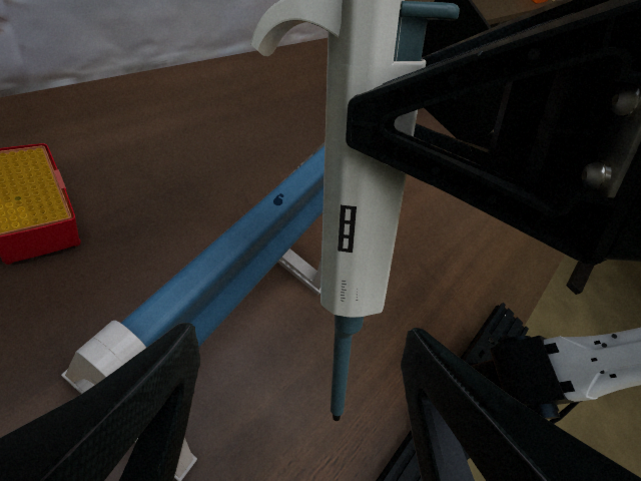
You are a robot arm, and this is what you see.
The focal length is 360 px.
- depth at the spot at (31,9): 464 millimetres
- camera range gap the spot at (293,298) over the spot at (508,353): 92 millimetres
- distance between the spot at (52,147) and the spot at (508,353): 662 millimetres
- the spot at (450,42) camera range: 1097 millimetres
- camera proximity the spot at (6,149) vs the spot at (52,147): the spot at (6,149)
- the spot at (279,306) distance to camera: 510 millimetres
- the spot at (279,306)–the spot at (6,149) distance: 390 millimetres
